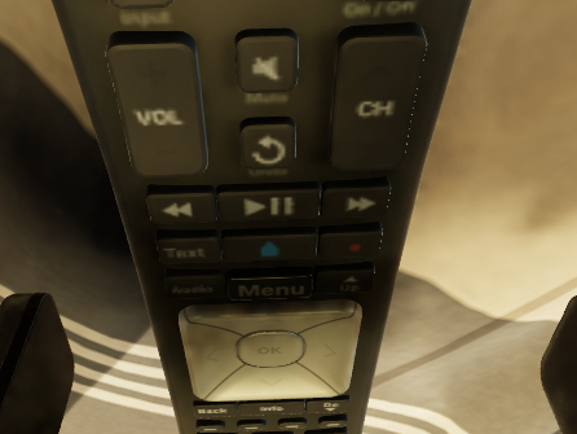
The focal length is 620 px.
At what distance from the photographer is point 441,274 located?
14.2cm

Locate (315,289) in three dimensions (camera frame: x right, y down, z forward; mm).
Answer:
(4, 12, 106)

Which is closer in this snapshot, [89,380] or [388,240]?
[388,240]

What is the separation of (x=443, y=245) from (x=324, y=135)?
0.200ft

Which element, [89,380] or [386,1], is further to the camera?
[89,380]

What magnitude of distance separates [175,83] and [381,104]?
0.025m

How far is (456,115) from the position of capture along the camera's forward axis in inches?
4.40

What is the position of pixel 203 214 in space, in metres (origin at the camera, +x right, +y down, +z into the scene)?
(-0.012, 0.000, 0.090)

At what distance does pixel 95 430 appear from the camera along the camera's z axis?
207 mm

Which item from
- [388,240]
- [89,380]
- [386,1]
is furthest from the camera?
[89,380]

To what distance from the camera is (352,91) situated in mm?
76

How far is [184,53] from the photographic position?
2.74 inches

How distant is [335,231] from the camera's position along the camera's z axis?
0.312 ft

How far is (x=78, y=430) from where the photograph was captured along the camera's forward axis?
8.15 inches

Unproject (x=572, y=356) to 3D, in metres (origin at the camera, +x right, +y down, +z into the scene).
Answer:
(0.044, 0.022, 0.098)

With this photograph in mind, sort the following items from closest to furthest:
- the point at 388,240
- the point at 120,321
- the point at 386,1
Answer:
the point at 386,1 → the point at 388,240 → the point at 120,321

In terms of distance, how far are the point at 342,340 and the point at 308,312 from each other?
0.012 metres

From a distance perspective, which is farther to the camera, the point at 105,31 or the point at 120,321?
the point at 120,321

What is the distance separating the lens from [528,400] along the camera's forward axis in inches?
8.00

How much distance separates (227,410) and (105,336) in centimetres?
4.0

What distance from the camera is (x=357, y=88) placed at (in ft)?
0.247

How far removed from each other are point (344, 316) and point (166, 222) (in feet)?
0.127

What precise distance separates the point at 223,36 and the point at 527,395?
17.4 cm
